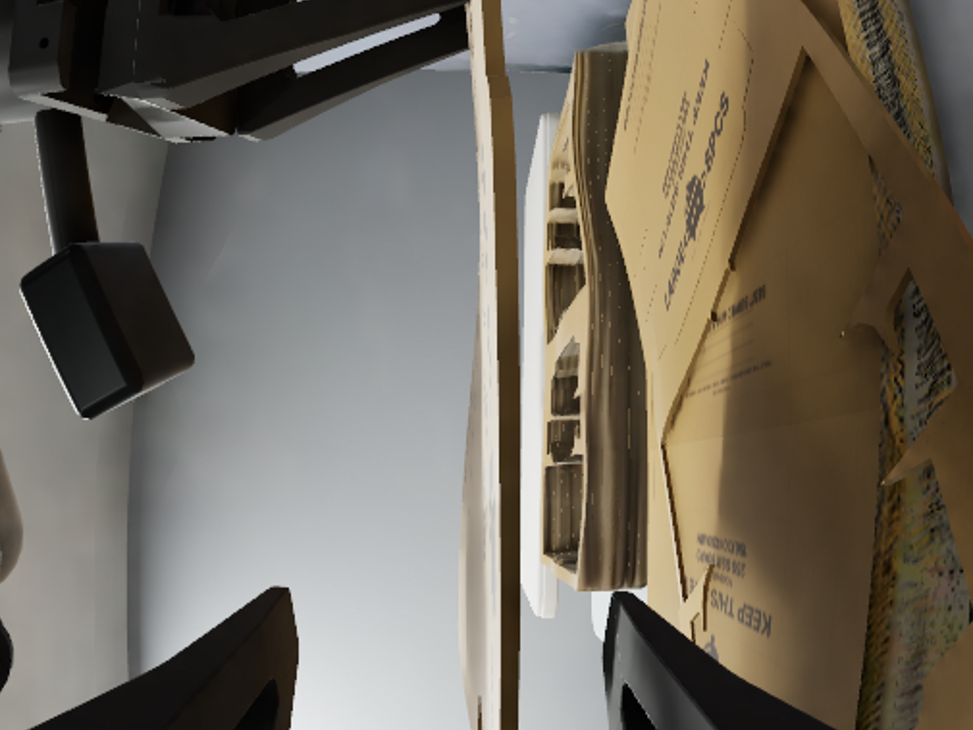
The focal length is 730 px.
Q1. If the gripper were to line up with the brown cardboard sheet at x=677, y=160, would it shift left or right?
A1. right

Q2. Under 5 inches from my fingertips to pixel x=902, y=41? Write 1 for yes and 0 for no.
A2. 0

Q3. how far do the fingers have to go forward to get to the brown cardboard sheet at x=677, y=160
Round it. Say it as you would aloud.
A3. thirteen inches

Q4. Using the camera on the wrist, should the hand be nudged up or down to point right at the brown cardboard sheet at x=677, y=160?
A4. up

